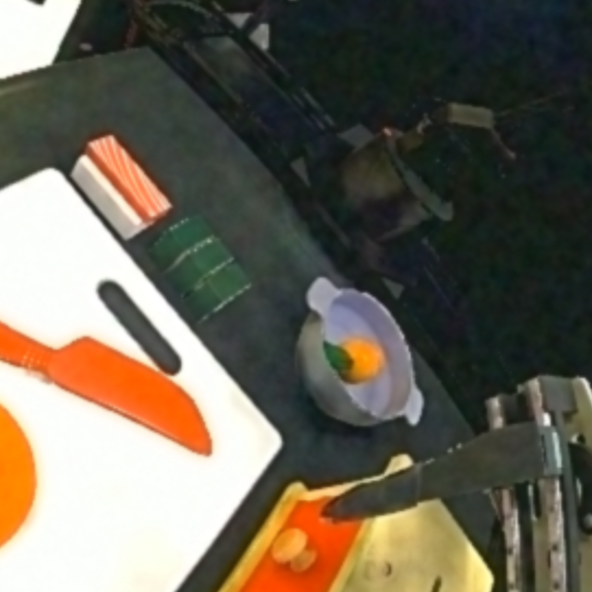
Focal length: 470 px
How much distance separates the camera from the toy salmon slice seen at x=151, y=208? Give it in inches.
12.7 inches.

How much distance separates the camera from the green block seen at x=193, y=232? Give it in inches.
13.1 inches.

How much distance separates the camera from the orange knife seen at x=121, y=379? Give it in inches.
10.8 inches.

